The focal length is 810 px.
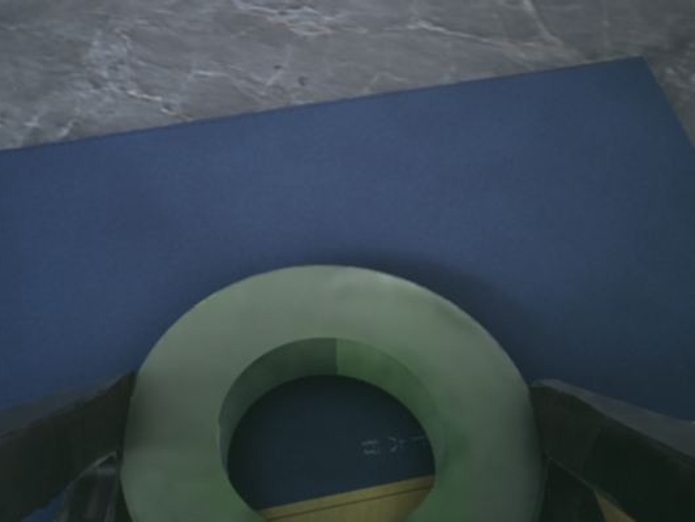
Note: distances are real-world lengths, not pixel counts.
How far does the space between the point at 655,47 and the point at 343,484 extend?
0.138 meters

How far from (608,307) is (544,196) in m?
0.027

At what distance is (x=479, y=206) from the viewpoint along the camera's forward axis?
166mm

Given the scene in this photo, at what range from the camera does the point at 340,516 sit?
133mm

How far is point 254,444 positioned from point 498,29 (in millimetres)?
125

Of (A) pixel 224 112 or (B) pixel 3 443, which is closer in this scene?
(B) pixel 3 443

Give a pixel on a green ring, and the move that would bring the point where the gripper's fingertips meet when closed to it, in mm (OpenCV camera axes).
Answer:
(180, 431), offset (-23, 1, -9)

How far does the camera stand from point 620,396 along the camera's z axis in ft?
0.480

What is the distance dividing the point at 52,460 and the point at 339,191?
90 mm

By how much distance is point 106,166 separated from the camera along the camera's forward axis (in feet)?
0.554

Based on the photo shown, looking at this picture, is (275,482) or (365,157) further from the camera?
(365,157)

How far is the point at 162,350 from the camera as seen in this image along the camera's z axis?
0.426 feet

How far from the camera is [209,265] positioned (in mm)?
157

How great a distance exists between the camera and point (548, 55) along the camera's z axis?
202mm

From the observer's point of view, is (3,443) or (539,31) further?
(539,31)

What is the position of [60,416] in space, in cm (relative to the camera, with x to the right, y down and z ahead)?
(-3.4, 1.8, 9.5)

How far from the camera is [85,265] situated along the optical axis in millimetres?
156

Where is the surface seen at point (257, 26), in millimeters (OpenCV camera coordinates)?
(-23, -59, 203)
